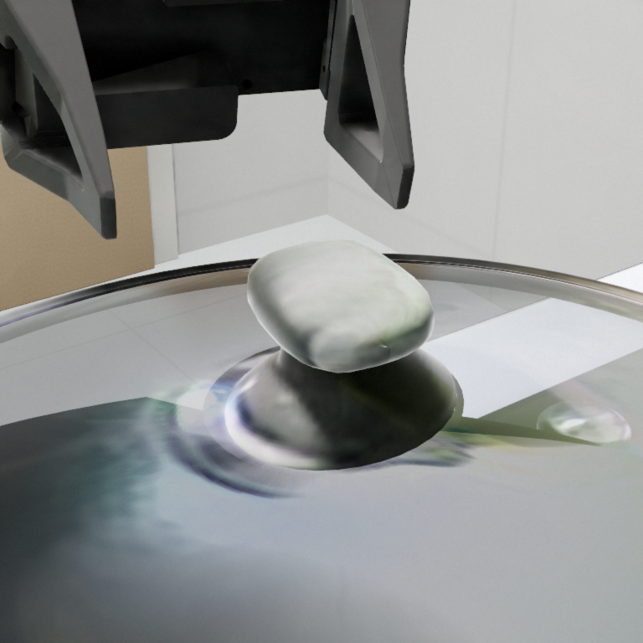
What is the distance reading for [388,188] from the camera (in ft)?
1.001

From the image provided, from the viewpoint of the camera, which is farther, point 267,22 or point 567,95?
point 567,95

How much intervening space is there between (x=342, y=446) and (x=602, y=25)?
1926 mm

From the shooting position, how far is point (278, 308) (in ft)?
0.757

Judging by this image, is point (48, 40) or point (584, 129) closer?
point (48, 40)

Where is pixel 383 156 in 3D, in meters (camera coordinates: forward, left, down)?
(0.306, -0.017, -0.044)

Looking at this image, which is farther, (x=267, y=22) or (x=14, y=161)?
(x=267, y=22)

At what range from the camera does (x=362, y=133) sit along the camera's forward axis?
1.102 ft

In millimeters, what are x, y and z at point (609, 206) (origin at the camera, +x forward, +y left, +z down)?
(2112, -533, -213)

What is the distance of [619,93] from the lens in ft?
6.621

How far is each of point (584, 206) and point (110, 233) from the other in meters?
1.970

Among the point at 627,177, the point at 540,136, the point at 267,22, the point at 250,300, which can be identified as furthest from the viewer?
the point at 540,136

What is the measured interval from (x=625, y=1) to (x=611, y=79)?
5.51 inches

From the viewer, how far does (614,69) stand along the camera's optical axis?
2012mm

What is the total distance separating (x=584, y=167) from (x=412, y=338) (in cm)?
199.3

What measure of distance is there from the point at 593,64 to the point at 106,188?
75.07 inches

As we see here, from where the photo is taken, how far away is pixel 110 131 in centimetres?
34.8

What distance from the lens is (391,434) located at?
23.2 cm

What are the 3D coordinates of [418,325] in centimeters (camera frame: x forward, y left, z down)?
(22.1, -1.9, 0.1)

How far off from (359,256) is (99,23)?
0.478 ft

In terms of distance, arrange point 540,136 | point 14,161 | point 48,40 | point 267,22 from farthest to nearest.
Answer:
point 540,136, point 267,22, point 14,161, point 48,40

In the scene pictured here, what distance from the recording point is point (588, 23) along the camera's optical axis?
2.032 m

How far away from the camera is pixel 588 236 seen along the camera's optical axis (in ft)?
7.132
